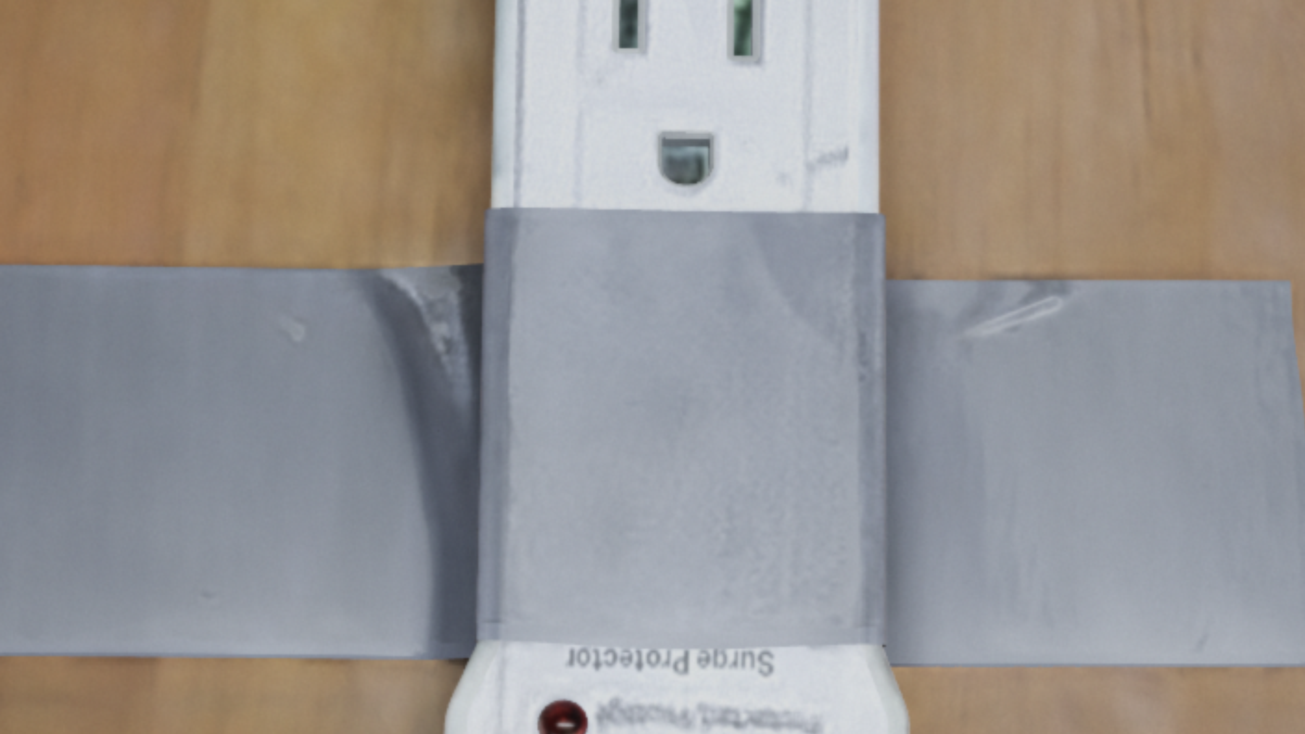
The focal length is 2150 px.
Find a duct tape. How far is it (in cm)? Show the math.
Position in the image: (584, 356)
Opposite edges: (532, 640), (537, 207)
Size in the image = √((537 - 532)² + (640 - 207)²) = 433 px
Real size ≈ 4.7 cm
Depth = focal length × real size / size in the image = 2150 × 4.7 / 433 = 23.3 cm
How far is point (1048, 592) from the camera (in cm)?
25.6
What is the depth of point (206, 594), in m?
0.256
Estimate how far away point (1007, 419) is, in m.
0.259
